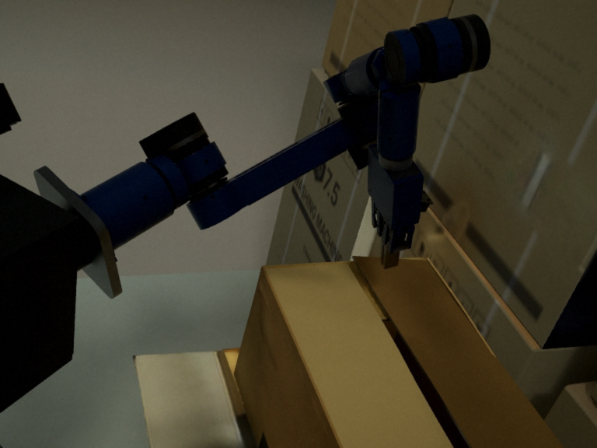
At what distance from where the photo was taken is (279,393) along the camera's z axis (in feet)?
3.405

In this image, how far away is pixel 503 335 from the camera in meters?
1.246

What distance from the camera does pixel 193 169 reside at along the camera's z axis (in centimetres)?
105.0

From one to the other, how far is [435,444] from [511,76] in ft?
2.261

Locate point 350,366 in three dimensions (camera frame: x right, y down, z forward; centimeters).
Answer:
(7.3, 19.8, 96.6)

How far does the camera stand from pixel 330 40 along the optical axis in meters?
2.036

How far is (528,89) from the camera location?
1.205 meters

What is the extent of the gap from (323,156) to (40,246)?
1.544 feet

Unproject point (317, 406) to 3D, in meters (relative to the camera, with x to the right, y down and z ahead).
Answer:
(0.025, 0.238, 0.910)

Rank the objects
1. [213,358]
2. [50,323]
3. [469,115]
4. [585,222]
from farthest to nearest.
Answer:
[469,115] > [213,358] > [585,222] > [50,323]

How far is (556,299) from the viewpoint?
1139 millimetres

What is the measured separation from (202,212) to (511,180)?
22.03 inches

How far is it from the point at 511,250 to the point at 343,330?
1.307ft

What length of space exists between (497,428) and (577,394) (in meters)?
0.254

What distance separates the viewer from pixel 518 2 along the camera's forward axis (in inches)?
48.54

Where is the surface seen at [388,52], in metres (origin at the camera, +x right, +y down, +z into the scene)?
(0.101, -0.194, 0.787)

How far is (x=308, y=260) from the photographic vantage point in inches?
81.57

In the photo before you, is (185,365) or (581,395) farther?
(185,365)

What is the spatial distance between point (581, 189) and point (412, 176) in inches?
15.11

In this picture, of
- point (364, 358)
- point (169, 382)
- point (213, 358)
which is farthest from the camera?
point (213, 358)

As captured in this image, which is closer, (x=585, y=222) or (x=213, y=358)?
(x=585, y=222)

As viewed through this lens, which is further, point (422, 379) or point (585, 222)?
point (422, 379)

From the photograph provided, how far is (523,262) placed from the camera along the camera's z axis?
1.214 m
